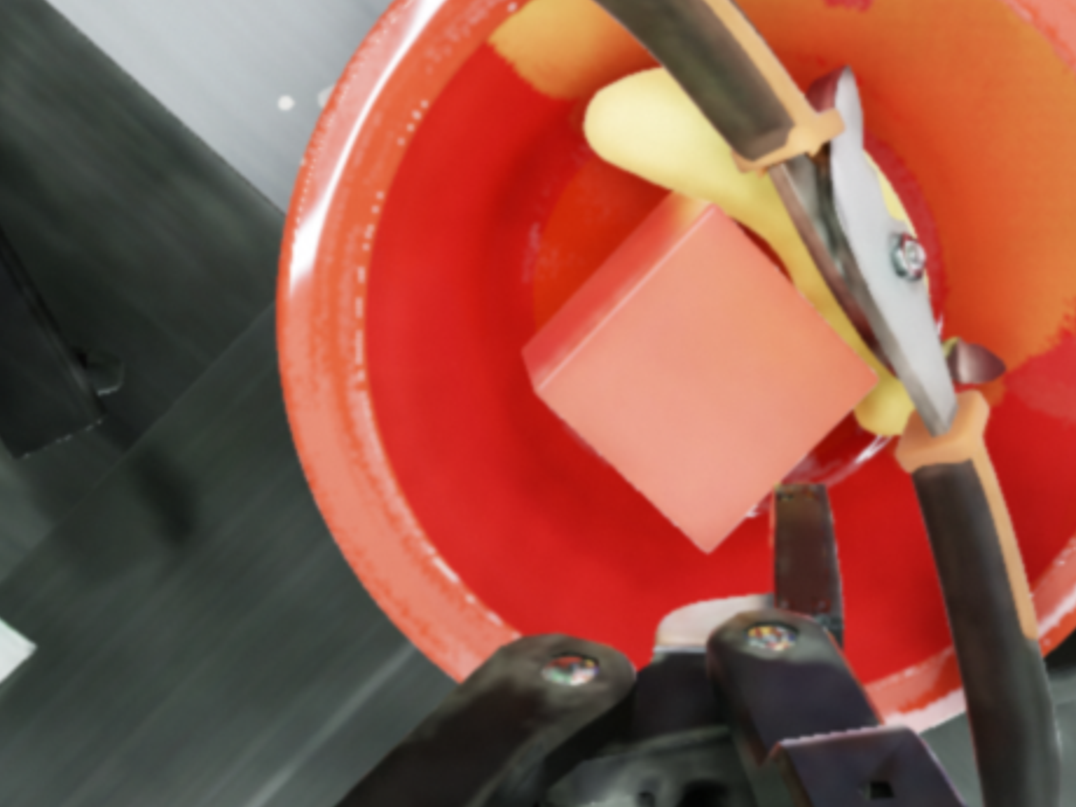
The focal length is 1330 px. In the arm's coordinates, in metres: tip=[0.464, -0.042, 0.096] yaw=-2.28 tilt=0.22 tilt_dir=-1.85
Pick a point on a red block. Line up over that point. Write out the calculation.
Red block: pixel (691, 321)
Going straight down, the gripper lands at: (809, 397)
Gap right in the image ≈ -0.022 m
Gap up in the image ≈ 0.015 m
Image right, in the arm's axes = (cos(yaw), sin(yaw)) = (cos(-2.28), sin(-2.28)) = (-0.651, -0.759)
Image up, in the arm's axes = (-sin(yaw), cos(yaw)) = (0.759, -0.651)
Move = gap right * image right + gap up * image up = -0.022 * (-0.651, -0.759) + 0.015 * (0.759, -0.651) = (0.026, 0.007) m
Goal = tip + move = (0.464, -0.042) + (0.026, 0.007) = (0.490, -0.035) m
Length of the move = sqrt(0.026^2 + 0.007^2) = 0.027 m
Lined up to begin with (within 0.02 m)? 0.027 >= 0.02, so no
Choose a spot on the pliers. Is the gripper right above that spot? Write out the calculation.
Pliers: pixel (978, 621)
Going straight down, the gripper lands at: (809, 397)
Gap right in the image ≈ 0.031 m
Gap up in the image ≈ -0.042 m
Image right, in the arm's axes = (cos(yaw), sin(yaw)) = (cos(-2.28), sin(-2.28)) = (-0.651, -0.759)
Image up, in the arm's axes = (-sin(yaw), cos(yaw)) = (0.759, -0.651)
Move = gap right * image right + gap up * image up = 0.031 * (-0.651, -0.759) + (-0.042) * (0.759, -0.651) = (-0.052, 0.004) m
Goal = tip + move = (0.464, -0.042) + (-0.052, 0.004) = (0.412, -0.038) m
Length of the move = sqrt((-0.052)^2 + 0.004^2) = 0.052 m
Lined up (within 0.02 m)? 0.052 >= 0.02, so no
